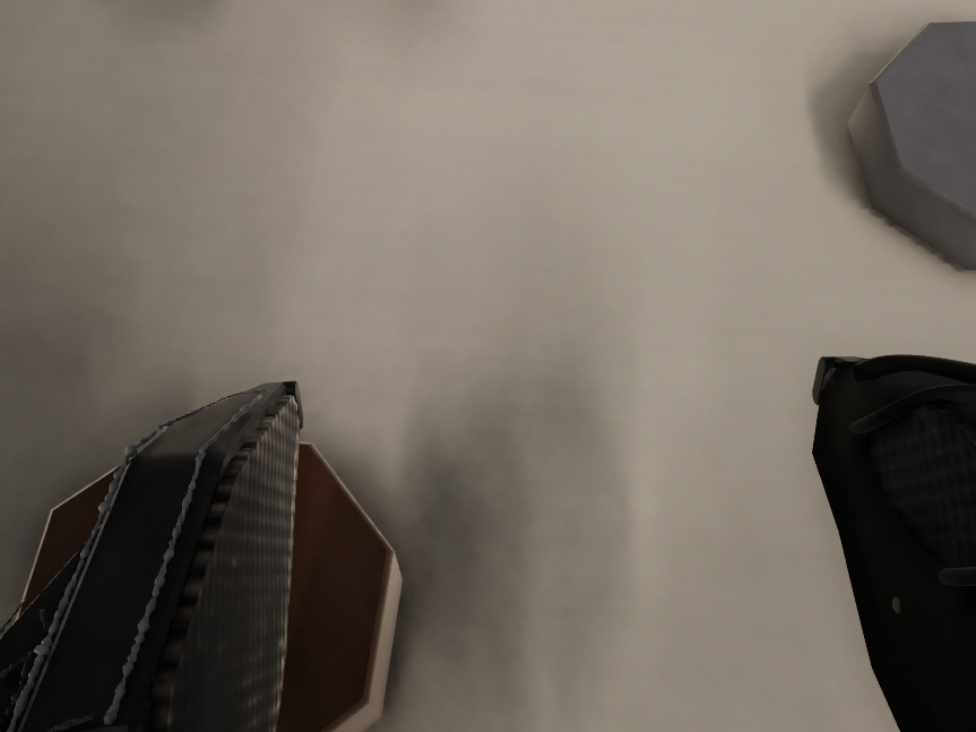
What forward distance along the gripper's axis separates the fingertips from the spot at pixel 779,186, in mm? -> about 66 millimetres
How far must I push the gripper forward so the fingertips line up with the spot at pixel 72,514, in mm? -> about 5 millimetres
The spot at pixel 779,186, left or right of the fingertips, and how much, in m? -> 0.045 metres right
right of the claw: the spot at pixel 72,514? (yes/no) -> no
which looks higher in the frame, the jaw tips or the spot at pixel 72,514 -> the jaw tips
